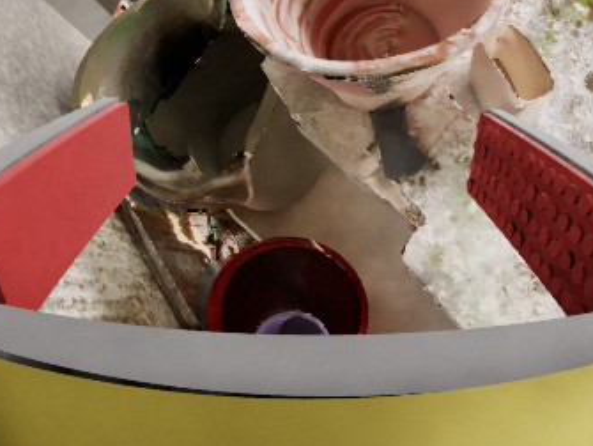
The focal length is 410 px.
how far away is point (161,115) from the camera in this shot
Report lengths in inches. Roughly is fine. Reply in plain English.
Answer:
Depth: 40 inches.
Depth check: is point (510,188) in front of point (239,301) from the camera's point of view? (yes/no)
Answer:
yes
What's the depth to point (84,215) in inches? Roughly is fine. Reply in plain English.
Answer:
Maybe 3 inches.
What's the camera's distance to point (498,131) in inches? Roughly is fine. Reply in plain English.
Answer:
The camera is 3 inches from point (498,131).
